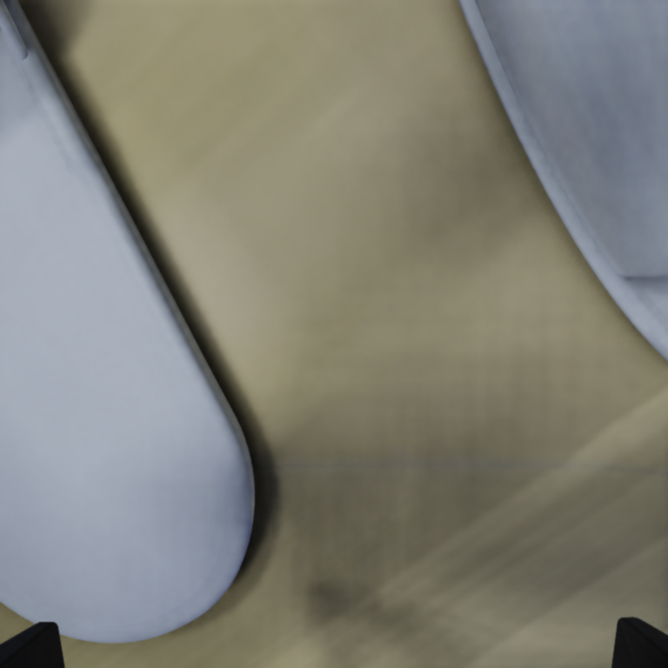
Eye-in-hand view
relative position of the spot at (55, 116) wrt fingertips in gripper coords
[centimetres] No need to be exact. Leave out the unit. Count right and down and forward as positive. (-6, -8, 6)
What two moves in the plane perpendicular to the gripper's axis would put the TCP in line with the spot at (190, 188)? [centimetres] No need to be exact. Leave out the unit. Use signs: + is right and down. (-4, -7)
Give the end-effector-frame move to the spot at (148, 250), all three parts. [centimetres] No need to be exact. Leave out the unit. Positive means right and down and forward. (-5, -5, 7)
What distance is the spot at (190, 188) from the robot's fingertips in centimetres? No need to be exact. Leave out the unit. 11
